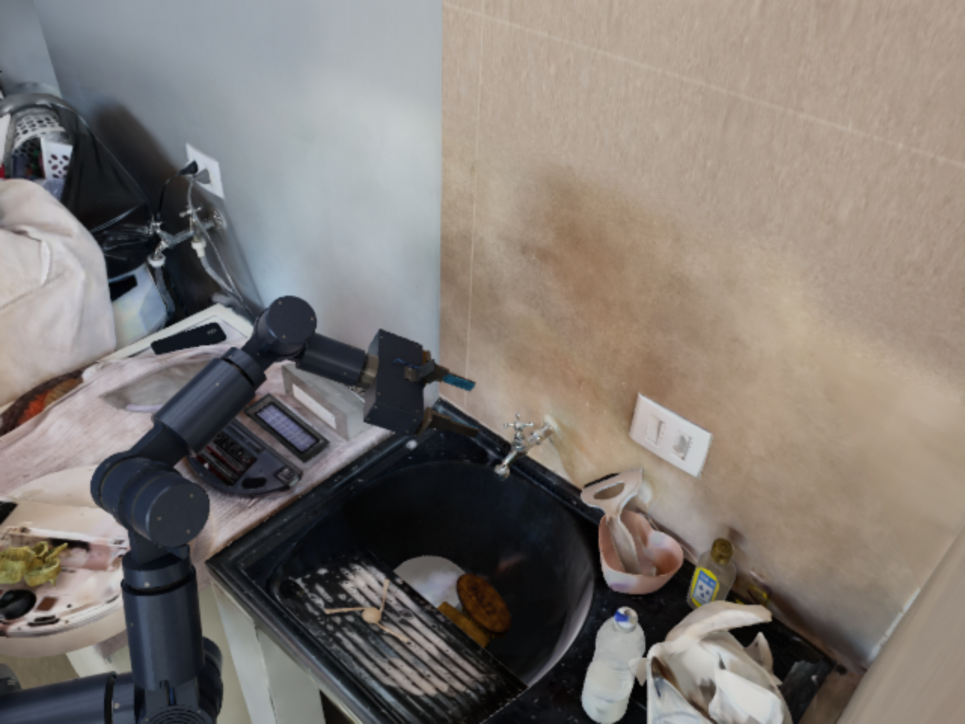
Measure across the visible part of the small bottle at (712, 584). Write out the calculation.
Physical size ≈ 5.6 cm
Endpoints: (692, 576), (728, 592)
Apparent size = √((728 - 692)² + (592 - 576)²) = 39 px
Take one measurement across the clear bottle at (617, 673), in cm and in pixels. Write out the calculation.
Physical size ≈ 5.8 cm
Endpoints: (589, 665), (634, 678)
Apparent size = √((634 - 589)² + (678 - 665)²) = 47 px
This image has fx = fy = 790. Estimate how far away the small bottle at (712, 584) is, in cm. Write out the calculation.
Distance = focal length · physical size / apparent size = 790 · 5.6 / 39 = 113.4 cm
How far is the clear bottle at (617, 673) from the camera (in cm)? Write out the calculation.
Distance = focal length · physical size / apparent size = 790 · 5.8 / 47 = 97.5 cm
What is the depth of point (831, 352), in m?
0.92
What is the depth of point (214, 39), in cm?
152.3
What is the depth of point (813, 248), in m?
0.87
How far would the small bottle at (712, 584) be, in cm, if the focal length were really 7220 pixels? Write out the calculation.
Distance = focal length · physical size / apparent size = 7220 · 5.6 / 39 = 1036.7 cm
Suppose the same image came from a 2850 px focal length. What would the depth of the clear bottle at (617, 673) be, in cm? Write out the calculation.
Distance = focal length · physical size / apparent size = 2850 · 5.8 / 47 = 351.7 cm
